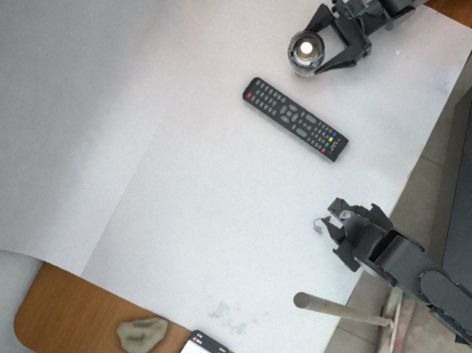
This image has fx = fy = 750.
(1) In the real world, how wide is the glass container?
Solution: The glass container is approximately 6 centimetres in width.
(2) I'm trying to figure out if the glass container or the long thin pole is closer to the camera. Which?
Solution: Between the glass container and the long thin pole, the one closer to the camera is the glass container.
